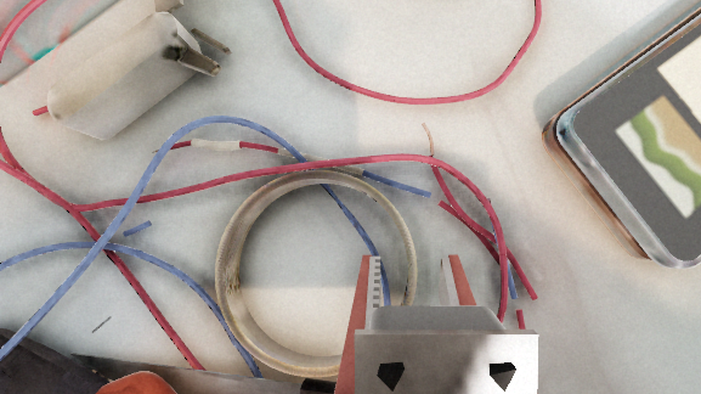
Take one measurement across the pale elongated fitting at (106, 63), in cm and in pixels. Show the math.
Physical size ≈ 6.1 cm
Endpoints: (47, 98), (178, 21)
Size in pixels = √((178 − 47)² + (98 − 21)²) = 152 px
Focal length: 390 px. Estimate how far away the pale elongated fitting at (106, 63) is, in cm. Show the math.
Depth = focal length × physical size / size in pixels = 390 × 6.1 / 152 = 15.7 cm
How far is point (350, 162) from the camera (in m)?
0.163
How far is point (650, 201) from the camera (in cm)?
16.3
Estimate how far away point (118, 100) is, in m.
0.169
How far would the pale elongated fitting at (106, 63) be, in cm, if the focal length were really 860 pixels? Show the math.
Depth = focal length × physical size / size in pixels = 860 × 6.1 / 152 = 34.5 cm
